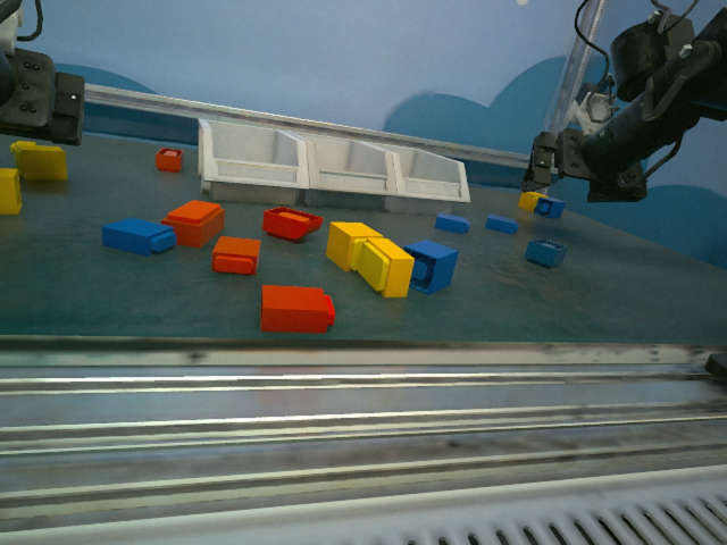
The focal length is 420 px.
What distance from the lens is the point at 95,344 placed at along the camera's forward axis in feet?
0.717

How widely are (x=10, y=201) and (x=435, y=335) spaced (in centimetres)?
36.1

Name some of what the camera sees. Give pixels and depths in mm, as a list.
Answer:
- red toy brick (304,307): 250 mm
- blue toy brick (548,260): 460 mm
- white container (276,172): 508 mm
- yellow toy brick (44,156): 459 mm

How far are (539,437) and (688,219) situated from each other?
2.347 feet

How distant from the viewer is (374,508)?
0.491ft

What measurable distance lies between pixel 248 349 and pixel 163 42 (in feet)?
2.479

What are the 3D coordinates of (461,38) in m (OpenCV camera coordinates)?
(0.206, -0.493, 0.892)

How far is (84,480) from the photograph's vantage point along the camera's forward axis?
144 millimetres

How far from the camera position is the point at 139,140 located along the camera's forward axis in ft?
2.710

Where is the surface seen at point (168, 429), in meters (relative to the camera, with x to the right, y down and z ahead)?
(-0.081, 0.066, 0.178)

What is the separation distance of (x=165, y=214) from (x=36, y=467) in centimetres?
31.7

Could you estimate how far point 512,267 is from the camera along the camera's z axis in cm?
44.9

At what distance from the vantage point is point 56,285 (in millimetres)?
258

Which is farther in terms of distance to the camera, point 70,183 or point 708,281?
point 708,281

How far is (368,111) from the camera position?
0.896m

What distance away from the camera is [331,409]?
0.197m

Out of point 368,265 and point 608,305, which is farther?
point 608,305

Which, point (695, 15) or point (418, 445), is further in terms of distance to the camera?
point (695, 15)
